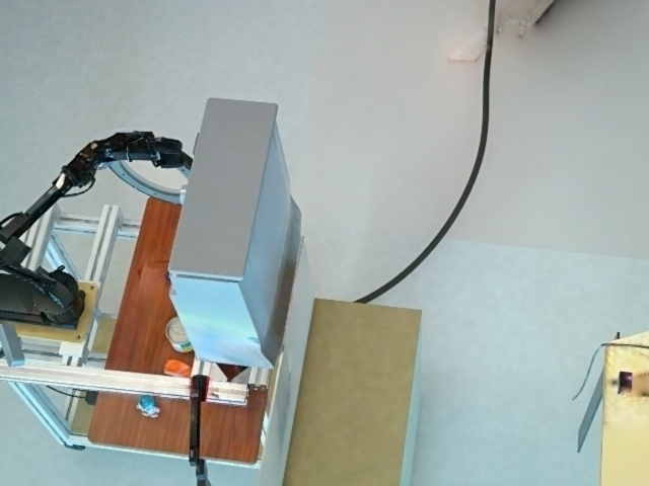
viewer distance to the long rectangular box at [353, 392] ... 2.7 metres.
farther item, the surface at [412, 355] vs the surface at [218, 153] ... The surface at [412, 355].
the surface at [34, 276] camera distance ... 2.4 metres.
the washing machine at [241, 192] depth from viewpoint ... 2.2 metres.
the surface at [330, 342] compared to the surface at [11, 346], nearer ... The surface at [11, 346].
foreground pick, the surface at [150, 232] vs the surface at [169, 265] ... The surface at [169, 265].
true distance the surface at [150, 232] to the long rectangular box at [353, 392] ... 0.6 metres.
